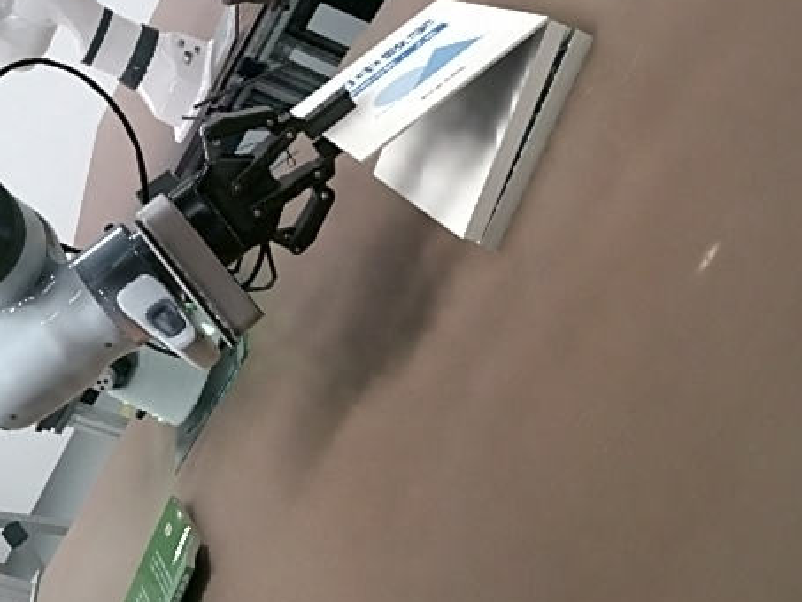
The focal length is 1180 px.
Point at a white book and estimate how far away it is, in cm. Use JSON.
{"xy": [418, 112], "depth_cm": 84.9}
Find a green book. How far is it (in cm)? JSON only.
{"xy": [170, 572], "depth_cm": 124.8}
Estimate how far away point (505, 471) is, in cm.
75.1
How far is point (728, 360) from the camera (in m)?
0.601
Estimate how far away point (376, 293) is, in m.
1.059
